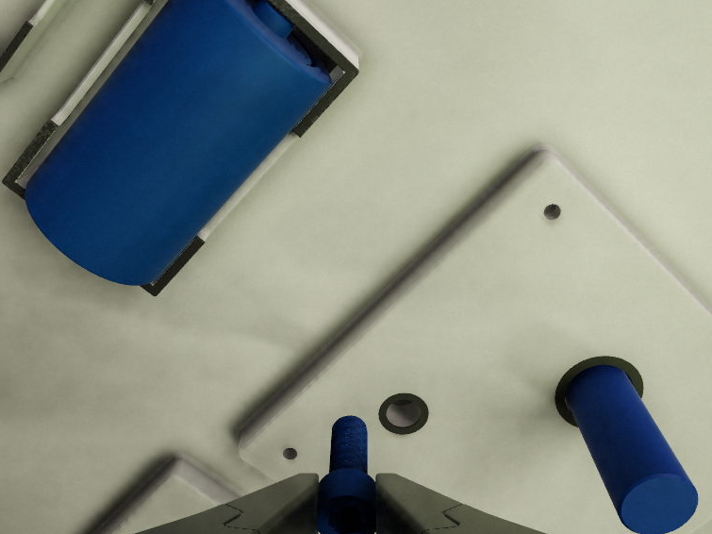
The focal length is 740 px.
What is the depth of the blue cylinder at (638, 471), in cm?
17.3
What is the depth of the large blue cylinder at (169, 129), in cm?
13.8
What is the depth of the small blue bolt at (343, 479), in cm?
14.2
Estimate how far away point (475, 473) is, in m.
0.197
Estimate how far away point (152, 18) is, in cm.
15.0
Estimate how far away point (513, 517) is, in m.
0.204
